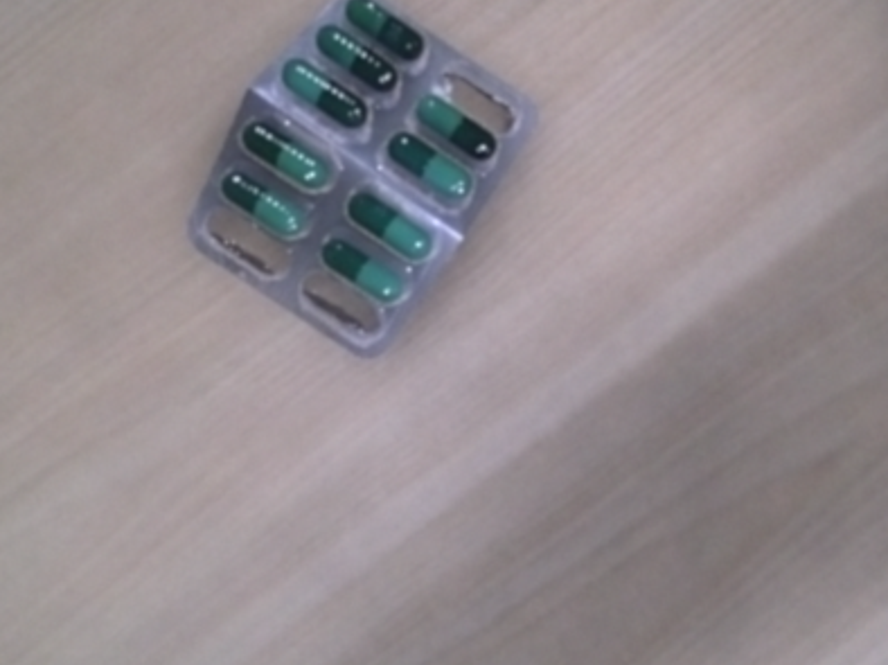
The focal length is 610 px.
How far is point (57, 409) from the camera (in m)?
0.15
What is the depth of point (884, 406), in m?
0.16
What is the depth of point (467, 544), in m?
0.15
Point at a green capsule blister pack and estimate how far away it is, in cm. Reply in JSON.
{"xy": [321, 165], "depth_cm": 12.8}
